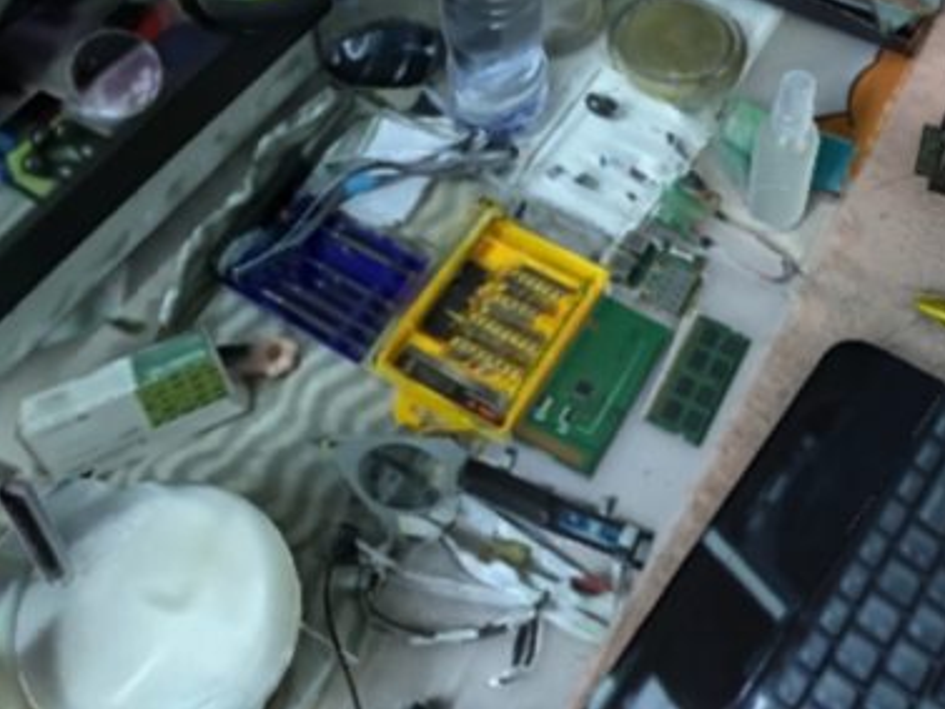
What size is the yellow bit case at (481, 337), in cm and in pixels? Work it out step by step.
Real size ~ 12.3 cm
Opposite edges: (421, 430), (547, 238)
Apparent size = sqrt((547 - 421)**2 + (430 - 238)**2) = 230 px
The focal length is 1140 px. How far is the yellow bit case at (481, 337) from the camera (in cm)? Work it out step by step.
Distance from the camera = focal length * real size / apparent size = 1140 * 12.3 / 230 = 61.0 cm
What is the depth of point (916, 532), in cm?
51.2
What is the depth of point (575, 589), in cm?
52.0
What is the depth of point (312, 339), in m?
0.60
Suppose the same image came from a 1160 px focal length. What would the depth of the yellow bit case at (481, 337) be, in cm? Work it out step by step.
Distance from the camera = focal length * real size / apparent size = 1160 * 12.3 / 230 = 62.0 cm
